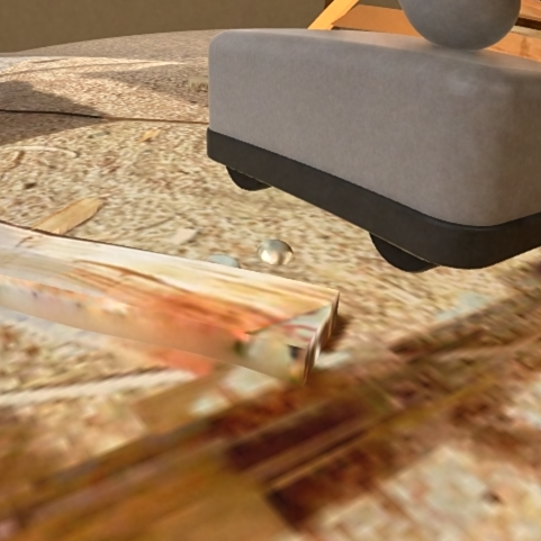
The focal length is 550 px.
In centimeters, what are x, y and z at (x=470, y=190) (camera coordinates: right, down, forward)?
(20.8, -8.9, 55.4)

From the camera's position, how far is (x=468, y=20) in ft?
2.212

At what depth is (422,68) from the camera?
0.549m

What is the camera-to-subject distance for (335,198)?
2.304 ft

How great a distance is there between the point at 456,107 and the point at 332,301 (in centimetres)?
23.6

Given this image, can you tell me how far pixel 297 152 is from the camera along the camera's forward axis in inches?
29.51

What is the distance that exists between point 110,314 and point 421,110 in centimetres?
37.8

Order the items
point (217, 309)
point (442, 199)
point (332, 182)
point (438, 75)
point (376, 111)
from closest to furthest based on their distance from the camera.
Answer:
point (217, 309) → point (438, 75) → point (442, 199) → point (376, 111) → point (332, 182)

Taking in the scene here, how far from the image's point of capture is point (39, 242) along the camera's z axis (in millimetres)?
655

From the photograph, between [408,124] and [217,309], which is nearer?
[217,309]

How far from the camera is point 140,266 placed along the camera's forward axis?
578 mm

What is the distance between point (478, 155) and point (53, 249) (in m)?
0.487

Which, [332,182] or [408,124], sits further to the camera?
[332,182]

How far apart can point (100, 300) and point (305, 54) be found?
0.409 metres

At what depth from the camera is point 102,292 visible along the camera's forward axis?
52.1 cm

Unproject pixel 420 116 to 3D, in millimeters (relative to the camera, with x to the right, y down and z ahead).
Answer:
(156, -168, 562)

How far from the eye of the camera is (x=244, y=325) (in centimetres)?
47.4
